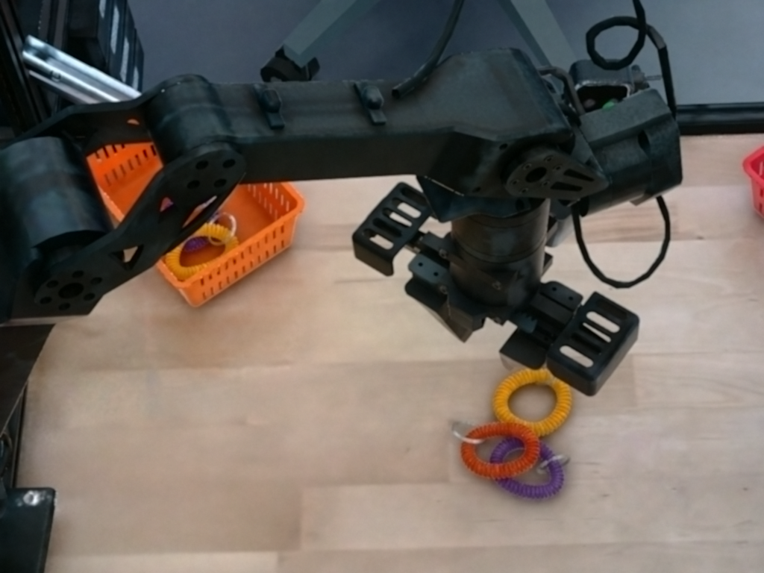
the red spiral plastic bracelet at 507,427 width - 2.1in
the purple spiral plastic bracelet at 526,490 distance from viewpoint - 42.4in
